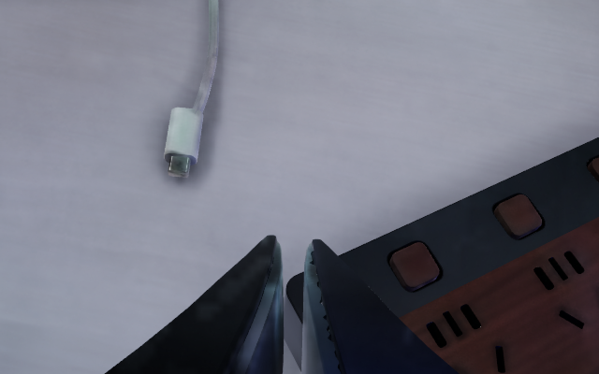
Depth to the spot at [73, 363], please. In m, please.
roughly 0.225 m
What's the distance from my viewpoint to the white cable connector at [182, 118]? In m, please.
roughly 0.265 m
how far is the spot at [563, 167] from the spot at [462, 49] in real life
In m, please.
roughly 0.087 m
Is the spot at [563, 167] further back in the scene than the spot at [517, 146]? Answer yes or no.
no
